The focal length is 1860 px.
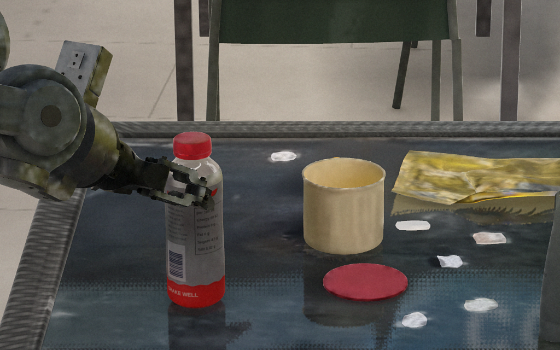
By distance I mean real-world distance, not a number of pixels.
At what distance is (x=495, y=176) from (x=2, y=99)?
832 millimetres

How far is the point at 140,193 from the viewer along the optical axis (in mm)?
1762

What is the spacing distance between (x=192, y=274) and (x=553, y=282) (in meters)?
0.37

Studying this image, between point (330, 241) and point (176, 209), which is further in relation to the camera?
point (330, 241)

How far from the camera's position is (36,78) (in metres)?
1.58

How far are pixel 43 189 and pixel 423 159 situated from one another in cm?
80.5

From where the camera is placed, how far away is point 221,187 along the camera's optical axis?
6.219 ft

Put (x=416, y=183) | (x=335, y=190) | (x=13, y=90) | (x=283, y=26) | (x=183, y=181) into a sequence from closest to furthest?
(x=13, y=90)
(x=183, y=181)
(x=335, y=190)
(x=416, y=183)
(x=283, y=26)

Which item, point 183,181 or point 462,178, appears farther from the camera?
point 462,178

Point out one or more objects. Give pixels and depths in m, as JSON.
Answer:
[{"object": "red round coaster", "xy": [389, 285], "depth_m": 1.975}, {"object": "crumpled yellow sheet", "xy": [497, 174], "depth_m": 2.228}, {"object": "cream mug", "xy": [332, 194], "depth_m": 2.022}]

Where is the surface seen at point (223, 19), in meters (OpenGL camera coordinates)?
(-0.114, 0.317, -3.794)

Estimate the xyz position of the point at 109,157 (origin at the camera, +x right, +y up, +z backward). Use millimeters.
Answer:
(-153, 15, -1674)

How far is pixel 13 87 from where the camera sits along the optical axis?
5.113 feet

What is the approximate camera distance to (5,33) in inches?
80.04

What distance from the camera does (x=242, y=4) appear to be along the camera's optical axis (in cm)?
378.4

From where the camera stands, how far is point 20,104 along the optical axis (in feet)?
5.09

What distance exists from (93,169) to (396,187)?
63.3 centimetres

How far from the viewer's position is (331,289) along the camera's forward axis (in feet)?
6.45
